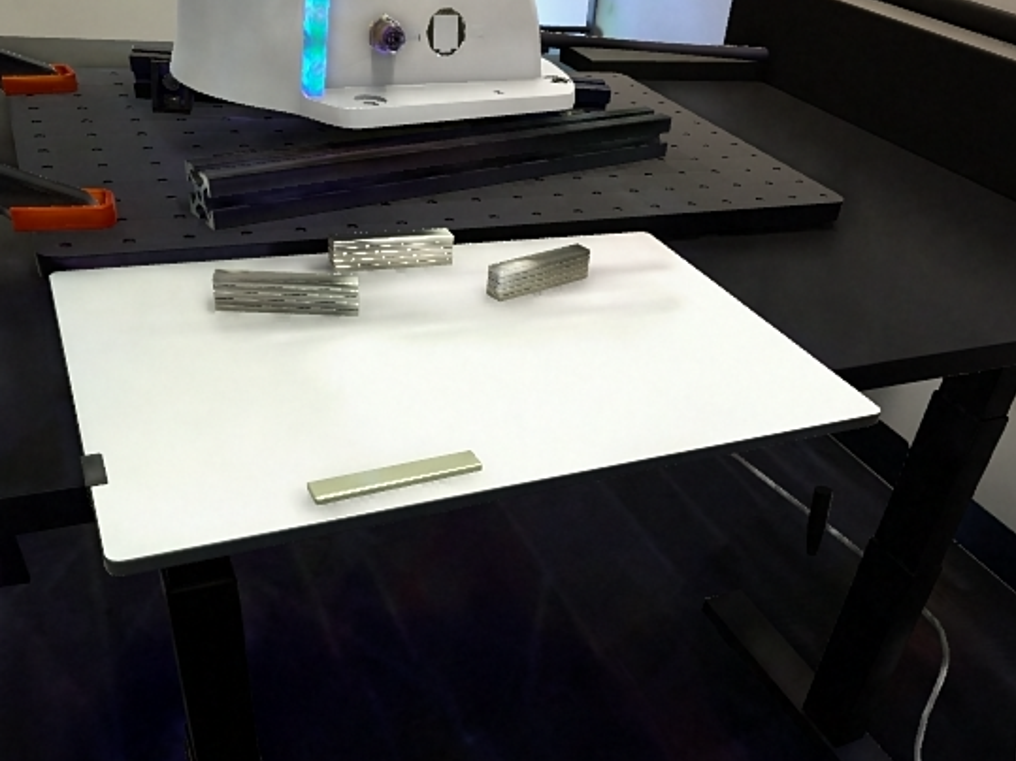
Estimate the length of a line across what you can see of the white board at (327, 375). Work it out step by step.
Real size ≈ 29.9 cm
Endpoints: (77, 426), (732, 295)
Size in the image = √((732 − 77)² + (426 − 295)²) = 668 px
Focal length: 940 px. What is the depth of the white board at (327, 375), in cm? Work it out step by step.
Distance from the camera = focal length × real size ÷ size in the image = 940 × 29.9 ÷ 668 = 42.1 cm
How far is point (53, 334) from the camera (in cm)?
37.6
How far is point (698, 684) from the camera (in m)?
1.482
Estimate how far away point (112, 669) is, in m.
1.363
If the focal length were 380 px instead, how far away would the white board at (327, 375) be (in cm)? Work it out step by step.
Distance from the camera = focal length × real size ÷ size in the image = 380 × 29.9 ÷ 668 = 17.0 cm
